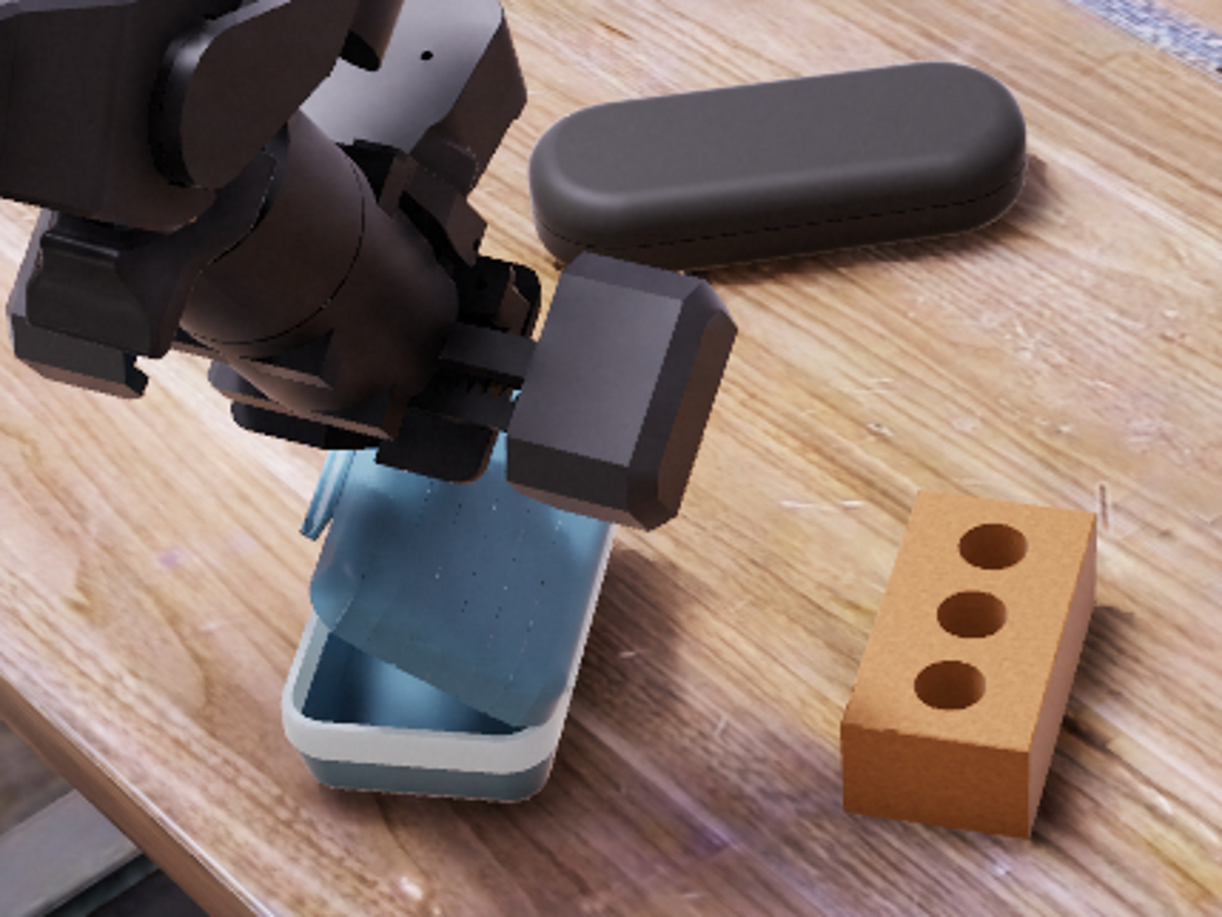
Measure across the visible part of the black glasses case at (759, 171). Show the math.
Physical size ≈ 16.0 cm
Opposite edges: (529, 202), (1027, 136)
Size in pixels = √((1027 - 529)² + (202 - 136)²) = 502 px
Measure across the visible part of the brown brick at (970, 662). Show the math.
Physical size ≈ 6.0 cm
Opposite edges: (871, 635), (1070, 690)
Size in pixels = √((1070 - 871)² + (690 - 635)²) = 206 px
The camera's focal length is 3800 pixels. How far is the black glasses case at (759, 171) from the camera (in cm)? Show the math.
Depth = focal length × physical size / size in pixels = 3800 × 16.0 / 502 = 121.1 cm
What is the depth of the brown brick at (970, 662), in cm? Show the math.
Depth = focal length × physical size / size in pixels = 3800 × 6.0 / 206 = 110.7 cm
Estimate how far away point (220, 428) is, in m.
1.17
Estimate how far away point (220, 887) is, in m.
1.04
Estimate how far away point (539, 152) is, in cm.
121.7
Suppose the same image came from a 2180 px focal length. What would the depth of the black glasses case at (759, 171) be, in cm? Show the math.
Depth = focal length × physical size / size in pixels = 2180 × 16.0 / 502 = 69.5 cm
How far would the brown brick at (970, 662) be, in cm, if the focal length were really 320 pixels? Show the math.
Depth = focal length × physical size / size in pixels = 320 × 6.0 / 206 = 9.3 cm
